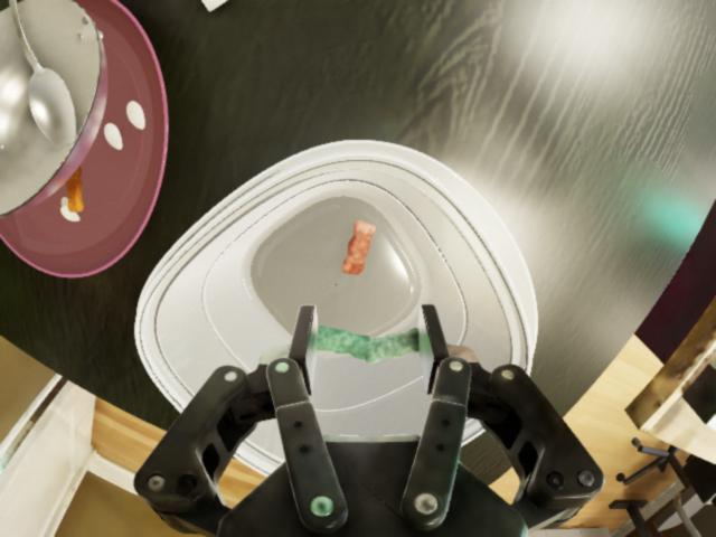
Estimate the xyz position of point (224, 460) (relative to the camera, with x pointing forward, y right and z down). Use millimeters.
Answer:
(114, -47, 68)

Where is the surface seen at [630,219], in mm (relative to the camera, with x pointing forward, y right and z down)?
(213, 193, -34)

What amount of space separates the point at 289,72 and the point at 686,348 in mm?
364

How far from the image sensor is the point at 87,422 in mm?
1171

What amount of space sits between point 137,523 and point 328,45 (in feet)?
6.444

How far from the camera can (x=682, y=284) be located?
0.257 m

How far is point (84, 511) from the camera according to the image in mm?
1114

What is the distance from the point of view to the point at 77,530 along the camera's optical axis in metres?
1.017

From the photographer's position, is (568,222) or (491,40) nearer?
(491,40)

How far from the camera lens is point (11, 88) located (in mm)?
142

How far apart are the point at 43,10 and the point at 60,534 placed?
191.3 cm

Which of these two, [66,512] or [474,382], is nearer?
[474,382]

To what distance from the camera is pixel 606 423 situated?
1341 millimetres

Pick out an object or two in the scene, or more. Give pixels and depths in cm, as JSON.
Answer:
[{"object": "pale green sweet", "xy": [395, 350], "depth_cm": 17.0}, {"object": "silver spoon", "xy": [55, 100], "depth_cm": 15.5}]

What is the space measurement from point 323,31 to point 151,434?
5.341 ft

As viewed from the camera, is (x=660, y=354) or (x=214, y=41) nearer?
(x=214, y=41)

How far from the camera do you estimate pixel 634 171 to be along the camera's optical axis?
19.9 cm

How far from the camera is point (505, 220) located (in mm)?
213
